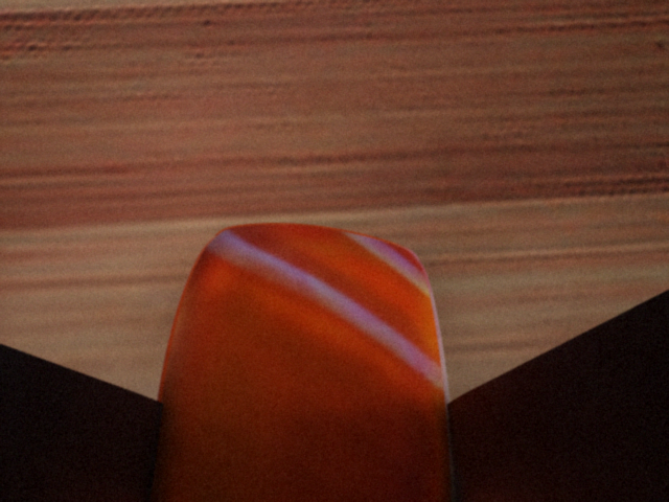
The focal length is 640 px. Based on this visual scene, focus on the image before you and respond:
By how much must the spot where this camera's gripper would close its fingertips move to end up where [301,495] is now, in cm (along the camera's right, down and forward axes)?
(0.1, -0.2, -1.9)

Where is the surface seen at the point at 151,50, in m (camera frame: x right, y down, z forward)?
(-0.043, -0.046, 0.149)

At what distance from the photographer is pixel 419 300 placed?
72 mm

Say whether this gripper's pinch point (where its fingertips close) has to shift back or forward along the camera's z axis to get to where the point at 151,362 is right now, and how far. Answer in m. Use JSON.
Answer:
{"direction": "forward", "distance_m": 0.038}

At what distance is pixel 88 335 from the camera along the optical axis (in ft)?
0.38

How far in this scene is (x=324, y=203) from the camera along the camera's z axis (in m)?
0.13

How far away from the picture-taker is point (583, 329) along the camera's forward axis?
117mm

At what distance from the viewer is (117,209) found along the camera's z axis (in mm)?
129

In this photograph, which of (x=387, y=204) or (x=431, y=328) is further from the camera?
(x=387, y=204)

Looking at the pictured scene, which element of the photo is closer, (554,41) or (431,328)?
(431,328)

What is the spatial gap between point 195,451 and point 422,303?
2.9cm

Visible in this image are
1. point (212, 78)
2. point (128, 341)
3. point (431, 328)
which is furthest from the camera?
point (212, 78)

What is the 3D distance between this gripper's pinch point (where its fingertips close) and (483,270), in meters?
0.06

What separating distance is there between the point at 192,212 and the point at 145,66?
1.64 inches

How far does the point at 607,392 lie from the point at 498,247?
9.8cm

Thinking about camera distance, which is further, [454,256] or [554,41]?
[554,41]

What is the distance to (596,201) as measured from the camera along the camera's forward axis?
0.13m

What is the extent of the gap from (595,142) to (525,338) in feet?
0.16

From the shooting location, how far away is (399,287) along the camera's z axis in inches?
2.89

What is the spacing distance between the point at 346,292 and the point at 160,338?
0.06 m

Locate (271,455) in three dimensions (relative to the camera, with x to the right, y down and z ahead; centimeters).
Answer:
(-0.6, 1.9, 5.9)

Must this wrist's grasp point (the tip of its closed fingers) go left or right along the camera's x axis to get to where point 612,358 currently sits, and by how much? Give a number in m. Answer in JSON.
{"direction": "right", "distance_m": 0.016}

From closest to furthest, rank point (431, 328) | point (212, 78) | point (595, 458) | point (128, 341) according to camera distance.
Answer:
point (595, 458) → point (431, 328) → point (128, 341) → point (212, 78)

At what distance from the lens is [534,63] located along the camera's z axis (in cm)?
14.7

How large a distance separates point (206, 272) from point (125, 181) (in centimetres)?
6.8

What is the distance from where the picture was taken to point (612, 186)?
132mm

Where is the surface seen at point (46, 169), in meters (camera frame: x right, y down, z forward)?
(-0.060, -0.017, 0.133)
